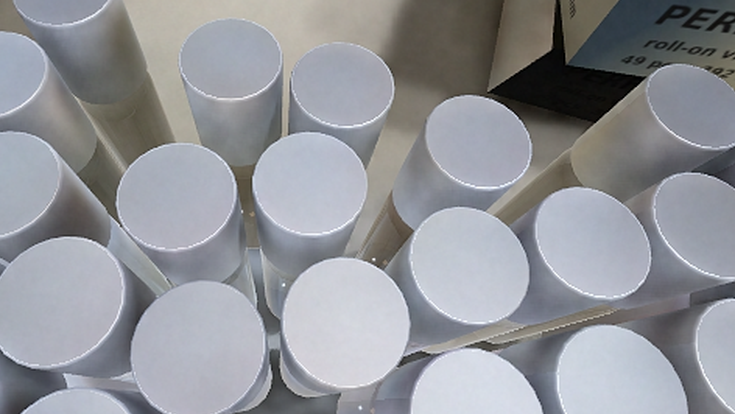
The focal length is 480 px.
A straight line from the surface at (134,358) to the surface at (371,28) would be 17 centimeters long.
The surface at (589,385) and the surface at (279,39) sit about 16 centimeters from each other.
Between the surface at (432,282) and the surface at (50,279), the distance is 5 centimeters.
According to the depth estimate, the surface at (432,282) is 7 centimeters from the camera.
